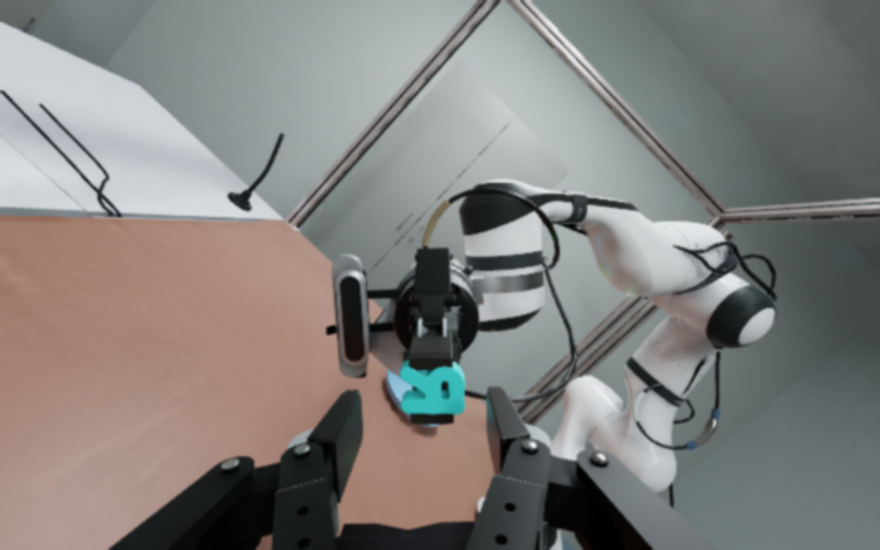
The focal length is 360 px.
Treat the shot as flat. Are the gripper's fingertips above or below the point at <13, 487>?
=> above
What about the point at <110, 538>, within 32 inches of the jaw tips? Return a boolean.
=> true
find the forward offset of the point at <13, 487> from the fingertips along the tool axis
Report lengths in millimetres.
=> 130 millimetres
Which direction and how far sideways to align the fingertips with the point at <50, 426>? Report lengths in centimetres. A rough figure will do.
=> left by 38 centimetres
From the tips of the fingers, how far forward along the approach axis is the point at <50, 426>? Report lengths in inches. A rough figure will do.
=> 7 inches
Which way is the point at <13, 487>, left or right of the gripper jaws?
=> left
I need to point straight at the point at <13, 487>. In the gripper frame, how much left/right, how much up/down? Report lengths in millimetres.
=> left by 358 millimetres, down by 143 millimetres
